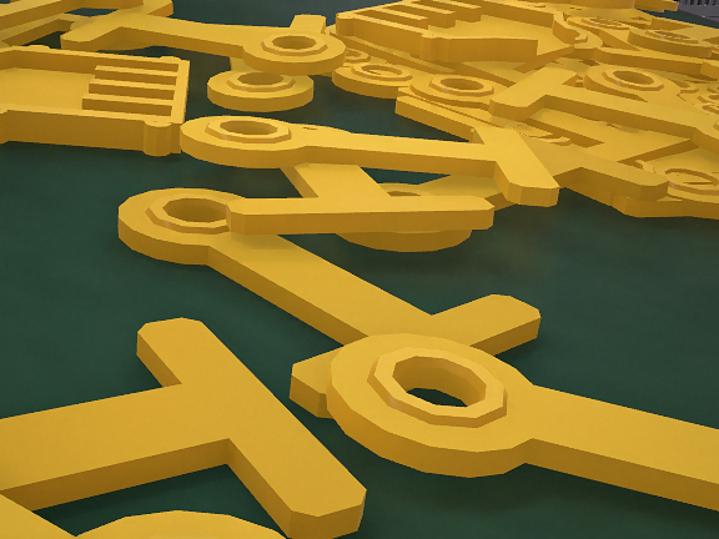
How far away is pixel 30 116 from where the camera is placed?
161mm

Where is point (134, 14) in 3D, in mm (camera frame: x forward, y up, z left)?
(220, 54, 47)

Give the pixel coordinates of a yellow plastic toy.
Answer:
(162, 439)

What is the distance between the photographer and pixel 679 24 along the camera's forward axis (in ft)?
0.957

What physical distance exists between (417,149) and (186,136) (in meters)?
0.034

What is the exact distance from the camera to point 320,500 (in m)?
0.083

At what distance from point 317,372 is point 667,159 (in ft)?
0.341

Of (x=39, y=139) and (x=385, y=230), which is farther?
(x=39, y=139)

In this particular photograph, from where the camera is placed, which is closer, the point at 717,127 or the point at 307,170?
the point at 307,170

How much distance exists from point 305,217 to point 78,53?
0.297ft

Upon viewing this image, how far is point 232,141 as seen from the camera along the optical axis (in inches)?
5.93

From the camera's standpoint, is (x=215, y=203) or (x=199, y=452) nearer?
(x=199, y=452)

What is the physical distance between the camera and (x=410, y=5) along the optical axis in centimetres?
25.2

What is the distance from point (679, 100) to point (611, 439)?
0.140 meters

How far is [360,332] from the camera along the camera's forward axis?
0.365ft

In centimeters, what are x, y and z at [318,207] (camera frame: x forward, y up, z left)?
(13.2, 0.8, 0.5)

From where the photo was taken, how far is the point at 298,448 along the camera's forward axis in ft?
0.294

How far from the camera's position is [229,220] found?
0.427 ft
